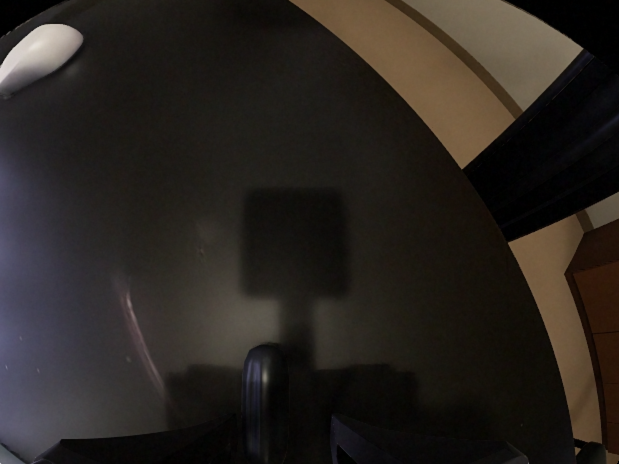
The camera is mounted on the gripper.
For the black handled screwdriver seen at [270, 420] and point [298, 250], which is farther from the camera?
Point [298, 250].
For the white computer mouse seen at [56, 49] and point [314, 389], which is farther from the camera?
The white computer mouse seen at [56, 49].
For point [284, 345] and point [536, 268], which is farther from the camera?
Point [536, 268].
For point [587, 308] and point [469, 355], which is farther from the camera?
Point [587, 308].
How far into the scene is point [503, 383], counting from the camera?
10.6cm.
